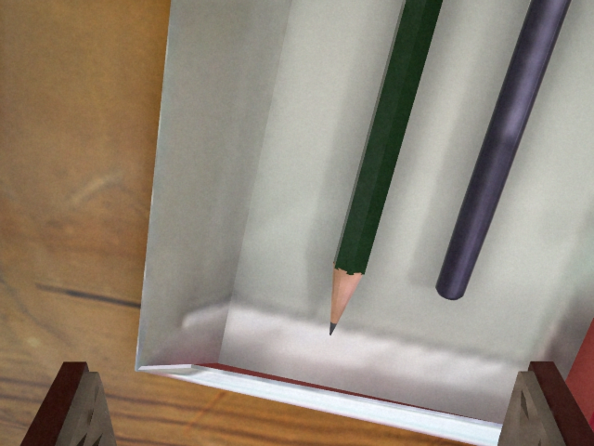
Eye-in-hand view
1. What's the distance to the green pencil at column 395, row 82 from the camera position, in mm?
118 millimetres.
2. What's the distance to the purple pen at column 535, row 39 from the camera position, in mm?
115 millimetres.
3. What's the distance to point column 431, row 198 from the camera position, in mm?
136 millimetres.
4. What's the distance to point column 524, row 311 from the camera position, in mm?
145 millimetres.
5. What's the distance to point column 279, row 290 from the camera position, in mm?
144 millimetres.
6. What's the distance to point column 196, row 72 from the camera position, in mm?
116 millimetres.
